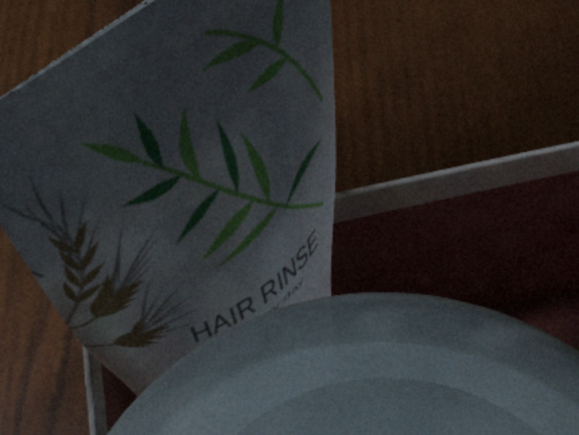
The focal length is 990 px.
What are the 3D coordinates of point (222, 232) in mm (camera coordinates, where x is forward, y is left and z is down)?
(194, 13, 3)

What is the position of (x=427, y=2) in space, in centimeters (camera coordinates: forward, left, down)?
(44.8, -6.2, -9.6)

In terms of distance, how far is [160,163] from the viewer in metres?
0.180

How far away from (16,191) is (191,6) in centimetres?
4.2

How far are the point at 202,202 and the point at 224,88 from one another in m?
0.023

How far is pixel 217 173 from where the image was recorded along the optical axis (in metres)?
0.189

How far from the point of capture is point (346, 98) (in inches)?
16.58

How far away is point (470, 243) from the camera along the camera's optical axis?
317 millimetres

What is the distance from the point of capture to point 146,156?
177 mm

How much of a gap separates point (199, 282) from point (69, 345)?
0.184 m

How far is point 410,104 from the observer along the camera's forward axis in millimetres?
417

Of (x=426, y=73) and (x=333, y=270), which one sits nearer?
(x=333, y=270)

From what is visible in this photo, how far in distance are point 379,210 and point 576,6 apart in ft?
0.660

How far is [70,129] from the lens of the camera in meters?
0.163

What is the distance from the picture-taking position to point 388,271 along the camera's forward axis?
1.053 feet

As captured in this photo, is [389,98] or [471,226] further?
[389,98]
